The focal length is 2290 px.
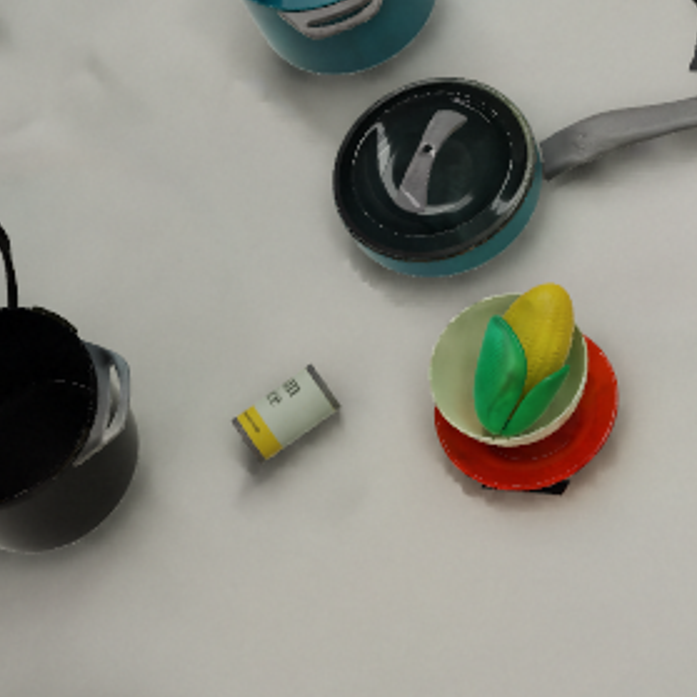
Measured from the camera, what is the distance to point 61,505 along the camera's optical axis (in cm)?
118.1

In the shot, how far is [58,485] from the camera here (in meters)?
1.166

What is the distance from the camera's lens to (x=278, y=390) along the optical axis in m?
1.202

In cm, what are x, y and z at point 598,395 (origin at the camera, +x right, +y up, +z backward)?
(12.7, -2.4, -116.5)

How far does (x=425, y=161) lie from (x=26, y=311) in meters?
0.225

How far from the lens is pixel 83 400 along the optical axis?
4.142 feet

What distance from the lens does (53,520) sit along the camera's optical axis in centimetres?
118.9

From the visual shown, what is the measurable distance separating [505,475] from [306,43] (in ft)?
0.921

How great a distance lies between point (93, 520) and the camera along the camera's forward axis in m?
1.210

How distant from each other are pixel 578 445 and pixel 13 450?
31.8cm

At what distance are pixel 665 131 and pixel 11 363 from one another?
376 mm

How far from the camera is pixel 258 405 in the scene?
3.940 ft

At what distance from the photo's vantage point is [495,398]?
3.740ft

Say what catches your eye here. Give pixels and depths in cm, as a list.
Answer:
- small spice jar (258,430): 119.4 cm
- toy food (500,341): 113.5 cm
- frying pan (560,158): 122.4 cm
- black pot (33,475): 125.0 cm
- cookware (460,133): 123.6 cm

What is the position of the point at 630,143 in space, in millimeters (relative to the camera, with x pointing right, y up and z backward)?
(150, 109, -1212)
